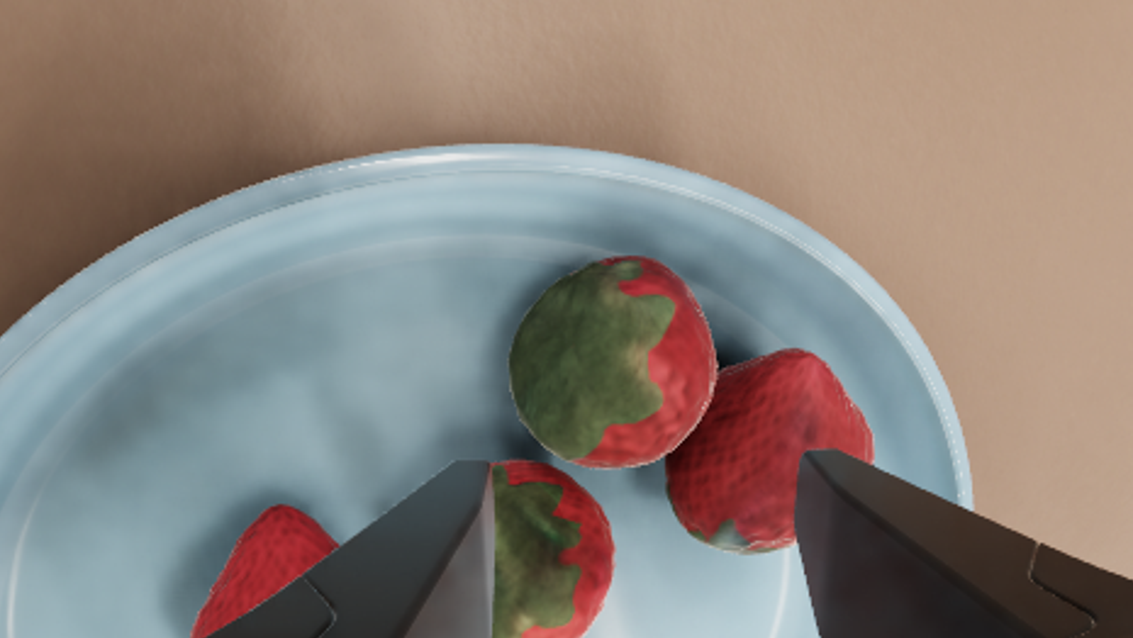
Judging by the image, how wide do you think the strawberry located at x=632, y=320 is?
Looks like 1.2 inches.

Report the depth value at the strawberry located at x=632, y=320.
Around 5.4 inches.

